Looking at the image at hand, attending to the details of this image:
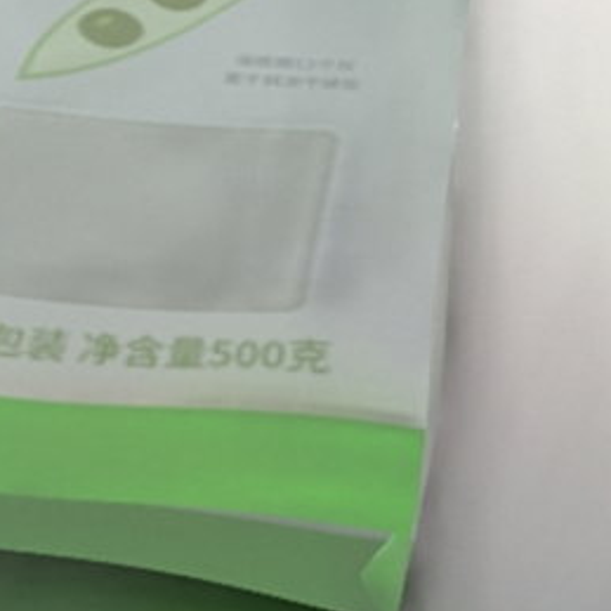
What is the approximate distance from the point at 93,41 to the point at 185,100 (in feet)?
0.10

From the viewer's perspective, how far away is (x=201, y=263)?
1.277 feet

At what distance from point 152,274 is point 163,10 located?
8.9 centimetres

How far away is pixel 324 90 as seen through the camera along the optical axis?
16.70 inches

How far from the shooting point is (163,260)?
391mm

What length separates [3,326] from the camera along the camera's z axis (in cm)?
37.8

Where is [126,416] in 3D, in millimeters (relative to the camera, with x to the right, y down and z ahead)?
(-36, 22, 363)

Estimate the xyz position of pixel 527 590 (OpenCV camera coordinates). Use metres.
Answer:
(0.047, 0.060, 0.378)

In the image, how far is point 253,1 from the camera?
1.474ft

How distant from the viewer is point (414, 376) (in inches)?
14.17

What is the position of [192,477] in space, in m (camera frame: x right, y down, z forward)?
(-0.022, 0.034, 0.352)

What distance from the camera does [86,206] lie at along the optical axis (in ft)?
1.31

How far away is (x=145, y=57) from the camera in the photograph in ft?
1.42

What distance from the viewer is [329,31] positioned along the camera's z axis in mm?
440
